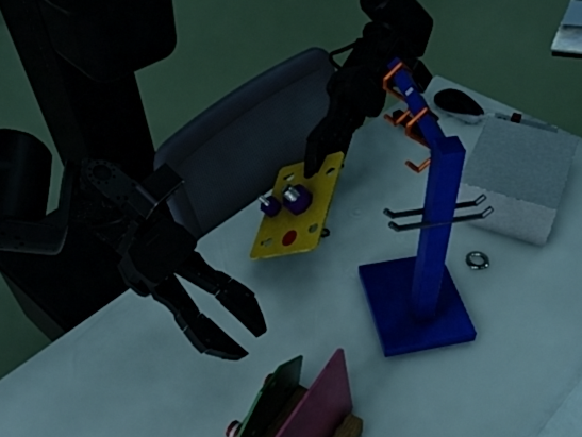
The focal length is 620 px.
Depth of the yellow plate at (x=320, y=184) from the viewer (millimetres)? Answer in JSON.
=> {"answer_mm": 905}
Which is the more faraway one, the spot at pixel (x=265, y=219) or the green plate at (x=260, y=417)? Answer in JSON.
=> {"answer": "spot at pixel (x=265, y=219)"}
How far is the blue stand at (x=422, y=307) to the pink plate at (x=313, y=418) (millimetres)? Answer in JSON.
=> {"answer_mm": 234}
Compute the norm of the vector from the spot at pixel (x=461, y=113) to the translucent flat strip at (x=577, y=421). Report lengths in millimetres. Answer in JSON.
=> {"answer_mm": 645}
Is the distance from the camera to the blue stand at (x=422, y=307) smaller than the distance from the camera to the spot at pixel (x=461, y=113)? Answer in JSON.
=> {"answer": true}
